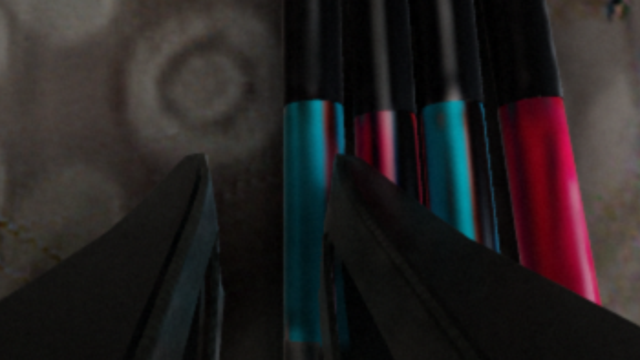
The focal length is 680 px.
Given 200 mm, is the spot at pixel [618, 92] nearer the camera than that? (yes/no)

yes

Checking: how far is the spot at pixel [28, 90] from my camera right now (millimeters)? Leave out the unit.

120

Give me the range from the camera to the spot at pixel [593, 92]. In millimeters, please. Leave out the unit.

124

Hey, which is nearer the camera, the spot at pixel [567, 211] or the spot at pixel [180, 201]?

spot at pixel [180, 201]

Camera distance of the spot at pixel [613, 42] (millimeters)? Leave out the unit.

126

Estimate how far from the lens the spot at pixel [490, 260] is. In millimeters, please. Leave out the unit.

66

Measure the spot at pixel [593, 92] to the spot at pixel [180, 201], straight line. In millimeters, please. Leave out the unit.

80

